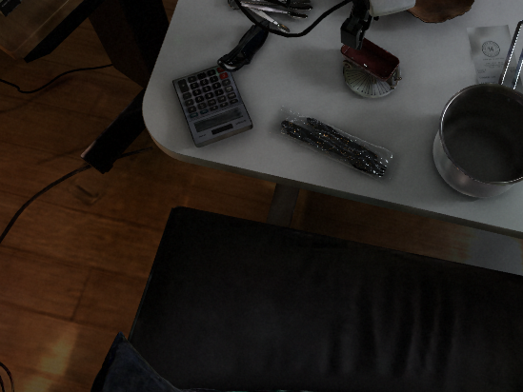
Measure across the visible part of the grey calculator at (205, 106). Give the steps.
Actual span ≈ 10.1 cm
Edges: (184, 114), (239, 94)
Span in the image = √((239 - 184)² + (114 - 94)²) = 59 px
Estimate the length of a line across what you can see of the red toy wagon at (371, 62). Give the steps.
Actual span ≈ 5.2 cm
Edges: (366, 72), (380, 47)
Span in the image = √((380 - 366)² + (72 - 47)²) = 29 px
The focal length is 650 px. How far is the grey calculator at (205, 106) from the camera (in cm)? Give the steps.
Distance from the camera = focal length × actual span / span in the image = 650 × 10.1 / 59 = 111.3 cm
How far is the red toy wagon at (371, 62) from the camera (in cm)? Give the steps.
Distance from the camera = focal length × actual span / span in the image = 650 × 5.2 / 29 = 116.6 cm
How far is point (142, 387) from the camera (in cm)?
98.1
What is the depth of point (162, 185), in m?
1.836
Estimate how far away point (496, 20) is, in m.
1.222
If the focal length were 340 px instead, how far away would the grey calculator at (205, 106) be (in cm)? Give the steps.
Distance from the camera = focal length × actual span / span in the image = 340 × 10.1 / 59 = 58.2 cm
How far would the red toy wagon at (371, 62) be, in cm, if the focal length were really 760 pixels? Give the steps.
Distance from the camera = focal length × actual span / span in the image = 760 × 5.2 / 29 = 136.3 cm
